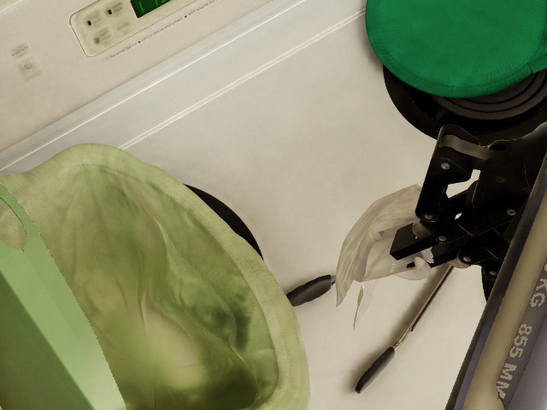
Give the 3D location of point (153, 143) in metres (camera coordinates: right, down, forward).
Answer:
(-0.121, -0.062, 1.282)

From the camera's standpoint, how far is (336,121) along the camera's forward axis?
1.27m

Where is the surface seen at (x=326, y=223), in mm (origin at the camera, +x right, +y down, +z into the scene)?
(51, 18, 1227)

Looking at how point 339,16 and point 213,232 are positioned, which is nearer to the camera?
point 213,232

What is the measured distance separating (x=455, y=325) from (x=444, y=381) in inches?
2.17

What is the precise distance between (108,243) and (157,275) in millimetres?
87

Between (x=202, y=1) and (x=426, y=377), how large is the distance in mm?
398

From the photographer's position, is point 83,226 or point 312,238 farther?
point 312,238

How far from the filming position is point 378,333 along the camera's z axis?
1.17 meters

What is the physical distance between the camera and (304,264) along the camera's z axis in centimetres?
121.1

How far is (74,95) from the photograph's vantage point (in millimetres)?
1155

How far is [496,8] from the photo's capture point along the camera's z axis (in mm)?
1289

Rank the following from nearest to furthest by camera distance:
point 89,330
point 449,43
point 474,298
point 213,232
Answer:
1. point 89,330
2. point 213,232
3. point 474,298
4. point 449,43

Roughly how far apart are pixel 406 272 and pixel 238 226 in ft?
1.50

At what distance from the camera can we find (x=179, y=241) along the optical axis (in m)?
1.02

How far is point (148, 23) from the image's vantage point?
3.764 ft

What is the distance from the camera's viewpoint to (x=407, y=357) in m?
1.16
